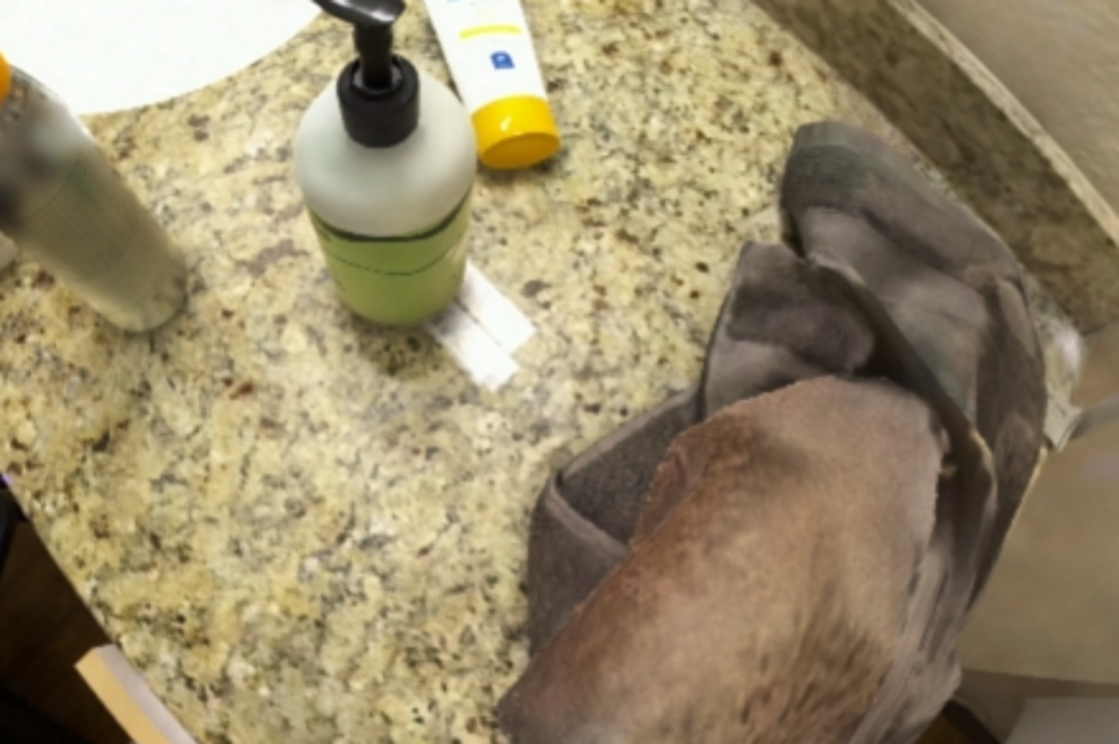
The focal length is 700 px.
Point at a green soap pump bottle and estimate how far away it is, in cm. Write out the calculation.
Pixel: (386, 233)
Endpoints: (303, 198), (473, 198)
Apparent size = 473 − 303 = 170 px
True size ≈ 6.2 cm
Distance = focal length × true size / apparent size = 700 × 6.2 / 170 = 25.5 cm
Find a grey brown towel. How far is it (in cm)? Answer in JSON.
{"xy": [801, 551], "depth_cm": 20.8}
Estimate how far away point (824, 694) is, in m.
0.20
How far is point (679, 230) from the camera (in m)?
0.37
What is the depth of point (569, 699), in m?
0.19
